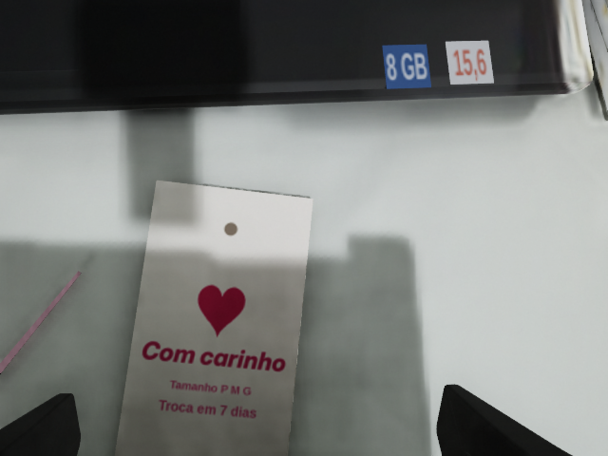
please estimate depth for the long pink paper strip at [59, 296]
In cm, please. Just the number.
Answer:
13.9
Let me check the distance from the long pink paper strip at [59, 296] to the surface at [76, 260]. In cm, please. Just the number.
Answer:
1.1
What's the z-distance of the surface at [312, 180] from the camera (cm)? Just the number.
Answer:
15.3
